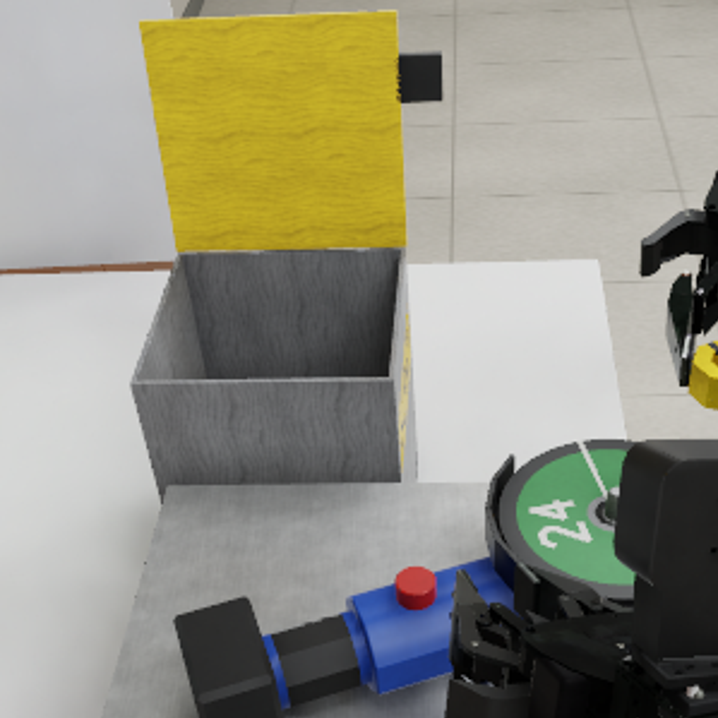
Need depth of the bin located at [282, 109] from the camera.
Answer: Roughly 916 mm.
470 mm: is the point at [250, 150] farther than that from the camera?
Answer: Yes.
Checking: how far is the point at [601, 627] from my camera right now?
Answer: Roughly 476 mm.
Q: distance between the bin located at [282, 109] and the point at [322, 464]?
Answer: Roughly 276 mm.
Using depth, how far is the point at [495, 411] from the point at [601, 627]?
Answer: Roughly 672 mm.
The point at [546, 308] or the point at [270, 594], which one's closer?
Answer: The point at [270, 594].
Order the point at [322, 464] and the point at [495, 411] by distance to the camera: which is closest?
Answer: The point at [322, 464].
